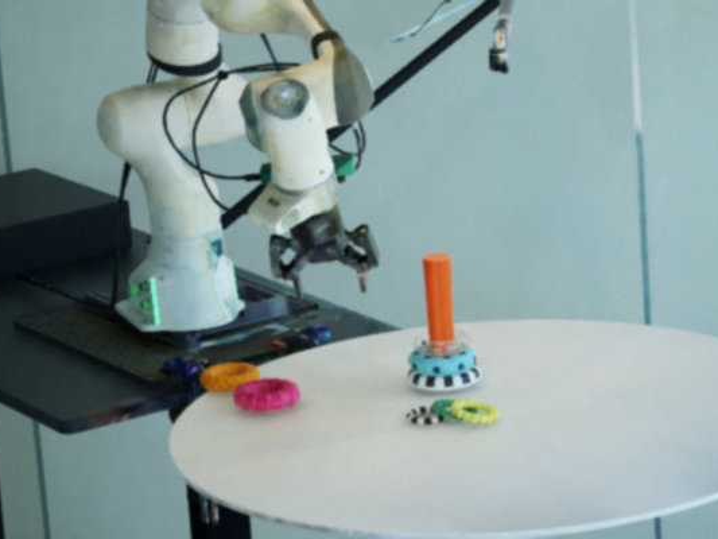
[request] Can you tell how far the yellow green ring at (492, 414) is from the camera, in feet?
[reply] About 14.3 feet.
[request] If you measured straight from the pink ring at (270, 396) to the yellow green ring at (492, 414) with a ruler, what would you get, in feet?
[reply] About 1.1 feet.
[request] Judge whether the pink ring at (270, 396) lies more than 7 feet away from the camera.
[reply] Yes.
[request] Tell me the distance from the viewpoint to the orange upright post at (437, 315). Answer in feet.
[reply] About 14.7 feet.
[request] What is the distance between the camera and the clear transparent ring at (420, 338), in feet?
[reply] About 14.8 feet.
[request] What distance is there between the orange ring at (233, 372) and the orange upright post at (437, 315), in feet?
[reply] About 1.1 feet.
[request] the point at (209, 344) further from lens than the point at (24, 173)
[reply] No.
